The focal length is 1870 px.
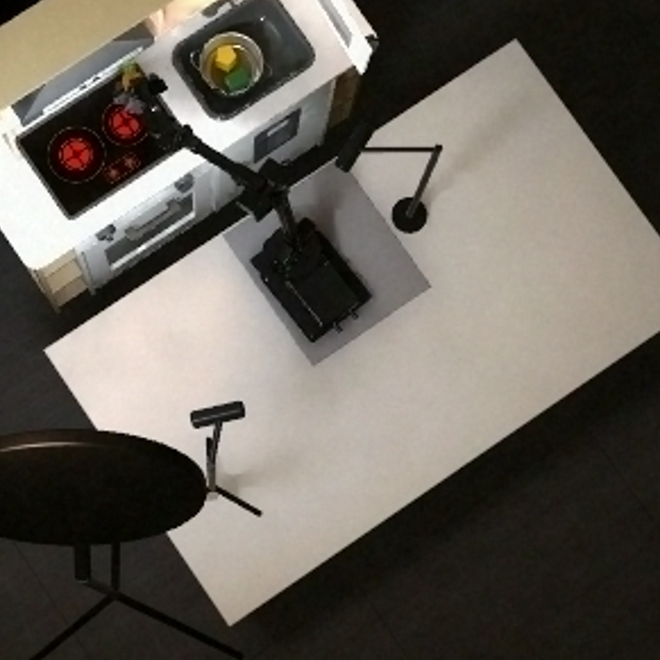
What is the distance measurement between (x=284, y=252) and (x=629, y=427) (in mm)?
1002

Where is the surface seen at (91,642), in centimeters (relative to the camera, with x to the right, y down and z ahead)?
(-50.0, 65.8, 391.9)

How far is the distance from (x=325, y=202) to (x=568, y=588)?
1007 millimetres

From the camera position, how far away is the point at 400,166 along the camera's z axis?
368.6 centimetres

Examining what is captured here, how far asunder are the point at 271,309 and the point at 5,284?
2.368ft

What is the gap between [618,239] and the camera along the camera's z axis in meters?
3.686

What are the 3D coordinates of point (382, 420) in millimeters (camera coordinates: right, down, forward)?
(100, 174, 3598)

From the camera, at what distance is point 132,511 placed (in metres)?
2.570

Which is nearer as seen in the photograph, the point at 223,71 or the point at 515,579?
the point at 223,71

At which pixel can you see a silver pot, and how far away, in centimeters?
(248,57), 363.6 centimeters

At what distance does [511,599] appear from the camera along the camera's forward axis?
156.90 inches

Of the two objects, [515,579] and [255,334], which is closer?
[255,334]

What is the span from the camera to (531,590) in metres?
3.991

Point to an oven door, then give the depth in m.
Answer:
(168,227), 3.958 m

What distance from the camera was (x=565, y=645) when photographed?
13.044 feet

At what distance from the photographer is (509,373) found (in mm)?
3628

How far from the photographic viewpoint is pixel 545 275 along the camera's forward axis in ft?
12.025

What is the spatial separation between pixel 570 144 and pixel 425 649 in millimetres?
1103
